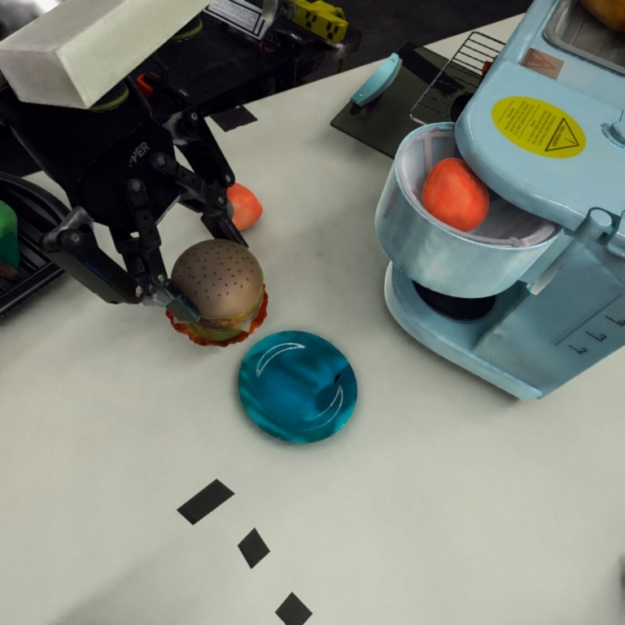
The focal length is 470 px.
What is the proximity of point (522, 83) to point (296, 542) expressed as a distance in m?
0.38

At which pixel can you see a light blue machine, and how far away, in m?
(568,283), 0.315 m

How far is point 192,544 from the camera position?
1.115ft

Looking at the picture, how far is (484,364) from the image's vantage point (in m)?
0.41

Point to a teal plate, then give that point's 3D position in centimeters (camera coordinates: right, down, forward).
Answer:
(299, 376), at (-1.2, 5.6, 41.8)

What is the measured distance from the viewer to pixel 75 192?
0.865ft

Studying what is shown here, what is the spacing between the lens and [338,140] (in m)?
0.60

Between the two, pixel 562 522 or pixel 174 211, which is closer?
pixel 562 522

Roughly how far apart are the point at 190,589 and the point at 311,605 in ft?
0.28

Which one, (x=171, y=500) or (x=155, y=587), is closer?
(x=155, y=587)

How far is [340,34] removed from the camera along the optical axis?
0.77 meters

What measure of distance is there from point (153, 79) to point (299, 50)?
0.756 feet

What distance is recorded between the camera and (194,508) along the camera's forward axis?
35.2 centimetres

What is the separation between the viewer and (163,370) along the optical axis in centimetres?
40.4

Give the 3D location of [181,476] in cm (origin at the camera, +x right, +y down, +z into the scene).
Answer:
(-10.1, 12.5, 36.2)

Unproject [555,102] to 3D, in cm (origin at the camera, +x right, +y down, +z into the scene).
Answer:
(17.3, -15.0, 33.8)

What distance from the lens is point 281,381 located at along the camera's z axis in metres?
0.41

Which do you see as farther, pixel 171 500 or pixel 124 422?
pixel 124 422

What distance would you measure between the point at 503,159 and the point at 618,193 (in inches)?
2.93
